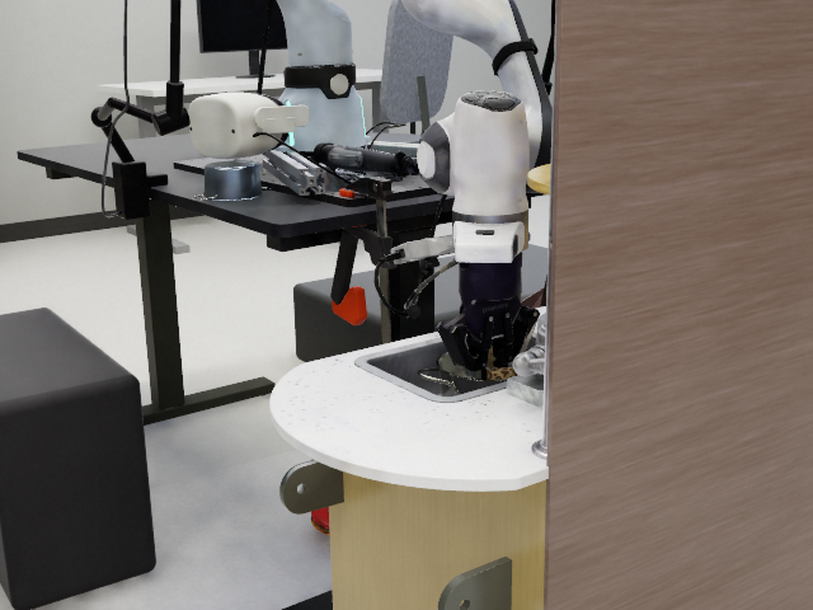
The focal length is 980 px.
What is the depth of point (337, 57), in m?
1.64
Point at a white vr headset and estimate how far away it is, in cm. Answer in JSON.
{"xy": [226, 137], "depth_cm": 148.2}
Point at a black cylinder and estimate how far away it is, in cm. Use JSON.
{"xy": [400, 164], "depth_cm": 153.2}
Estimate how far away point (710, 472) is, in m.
1.02
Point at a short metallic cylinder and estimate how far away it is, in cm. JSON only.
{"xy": [230, 176], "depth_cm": 150.7}
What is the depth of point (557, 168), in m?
0.82
